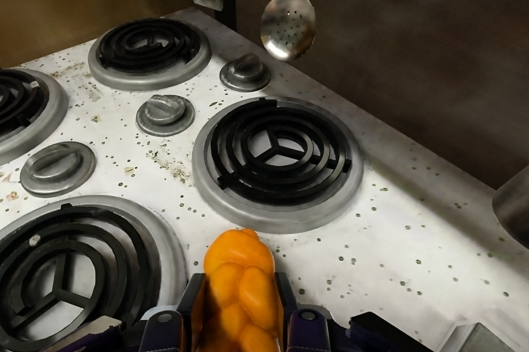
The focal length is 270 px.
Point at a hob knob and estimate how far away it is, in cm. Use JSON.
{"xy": [49, 162], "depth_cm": 20.3}
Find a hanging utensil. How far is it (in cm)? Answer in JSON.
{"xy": [292, 54], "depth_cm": 20.2}
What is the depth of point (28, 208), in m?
0.20
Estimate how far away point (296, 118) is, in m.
0.23
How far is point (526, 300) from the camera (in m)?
0.16
